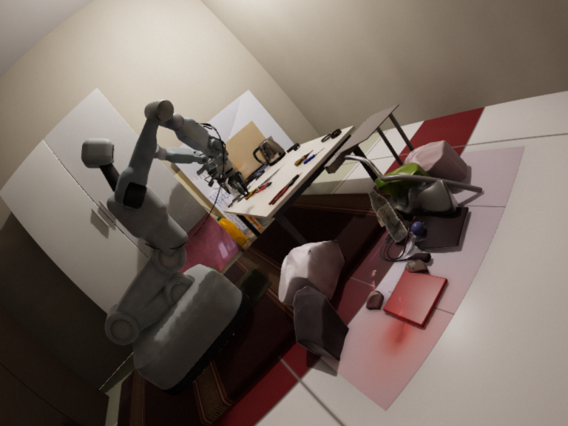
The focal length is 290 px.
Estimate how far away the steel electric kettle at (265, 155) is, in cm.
198.7
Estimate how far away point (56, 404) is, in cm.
109.6
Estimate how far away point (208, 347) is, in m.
1.05
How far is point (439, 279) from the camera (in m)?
0.73
